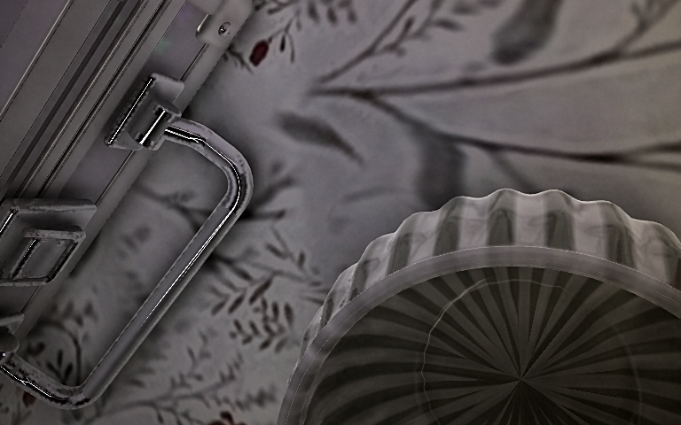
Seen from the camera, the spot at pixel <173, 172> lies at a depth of 19.2 cm.
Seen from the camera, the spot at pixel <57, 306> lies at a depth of 21.1 cm.
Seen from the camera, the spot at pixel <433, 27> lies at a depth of 16.2 cm.
